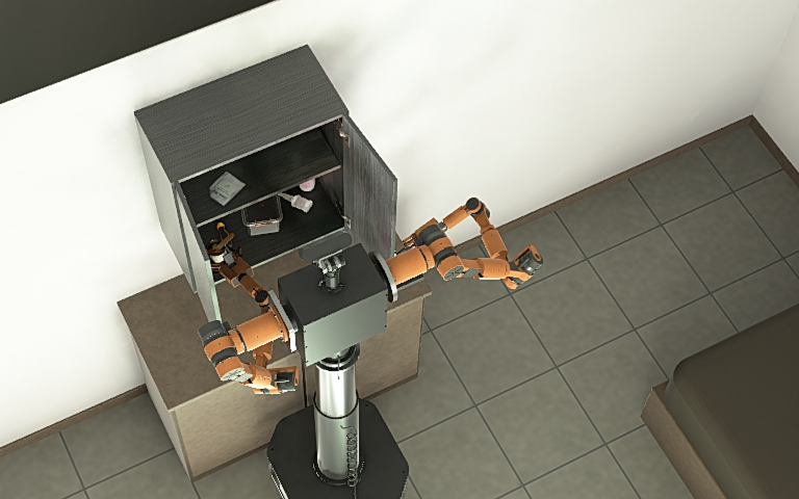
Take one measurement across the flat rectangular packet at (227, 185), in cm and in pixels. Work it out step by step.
Real span: about 10.7 cm
Edge pixels: (214, 199), (236, 177)
Span in pixels = sqrt((236 - 214)^2 + (199 - 177)^2) = 31 px
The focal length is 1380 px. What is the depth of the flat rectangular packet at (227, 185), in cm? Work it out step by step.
Distance = focal length * real span / span in pixels = 1380 * 10.7 / 31 = 476.3 cm
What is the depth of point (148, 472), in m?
5.65
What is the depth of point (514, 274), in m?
4.44
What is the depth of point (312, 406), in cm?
538.4
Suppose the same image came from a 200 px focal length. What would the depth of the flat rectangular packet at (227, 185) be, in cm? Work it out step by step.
Distance = focal length * real span / span in pixels = 200 * 10.7 / 31 = 69.0 cm
